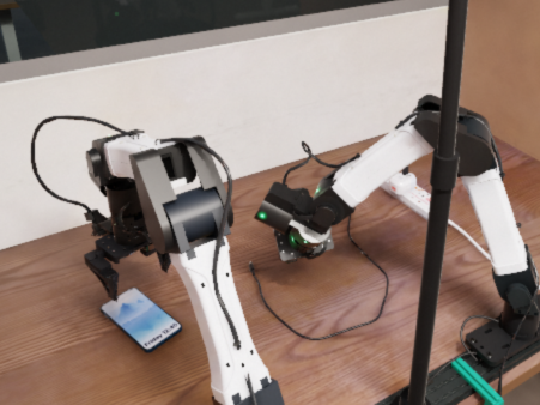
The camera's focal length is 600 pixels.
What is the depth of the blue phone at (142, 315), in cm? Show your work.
True size ≈ 7.8 cm
Edges: (125, 335), (154, 303)
Apparent size = √((154 − 125)² + (335 − 303)²) = 43 px
Depth = focal length × true size ÷ apparent size = 600 × 7.8 ÷ 43 = 108.8 cm
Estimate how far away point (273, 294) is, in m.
1.17
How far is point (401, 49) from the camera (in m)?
1.71
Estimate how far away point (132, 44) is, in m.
1.31
